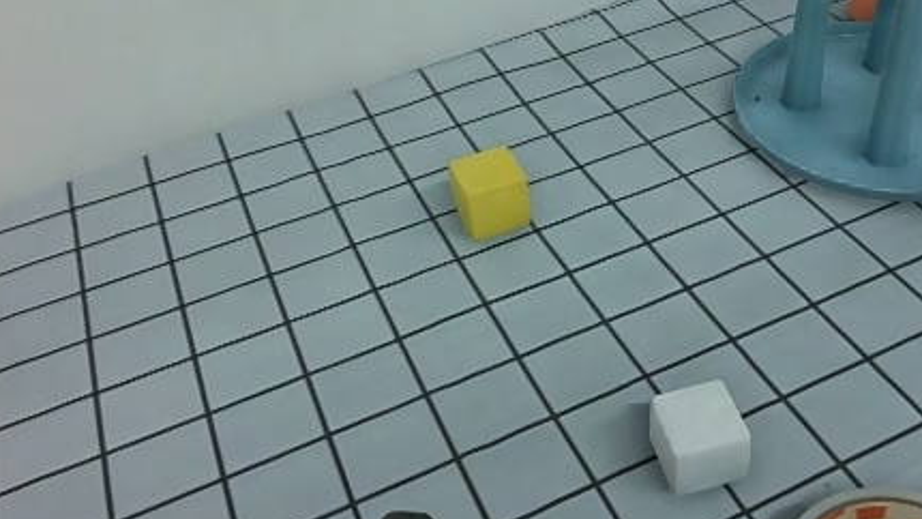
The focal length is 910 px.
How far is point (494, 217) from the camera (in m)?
0.498
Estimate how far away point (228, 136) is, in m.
0.600
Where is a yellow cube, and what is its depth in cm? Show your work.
Position in the image: (489, 181)
Edge pixels: (478, 152), (504, 231)
Apparent span = sqrt((504 - 478)^2 + (231 - 152)^2) = 83 px
Physical span: about 4.6 cm
Depth = focal length * physical span / apparent span = 910 * 4.6 / 83 = 50.4 cm
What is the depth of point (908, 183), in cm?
50.9
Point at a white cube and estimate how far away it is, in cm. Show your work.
Position in the image: (689, 436)
Edge pixels: (686, 388), (714, 486)
Apparent span = sqrt((714 - 686)^2 + (486 - 388)^2) = 102 px
Physical span: about 4.1 cm
Depth = focal length * physical span / apparent span = 910 * 4.1 / 102 = 36.6 cm
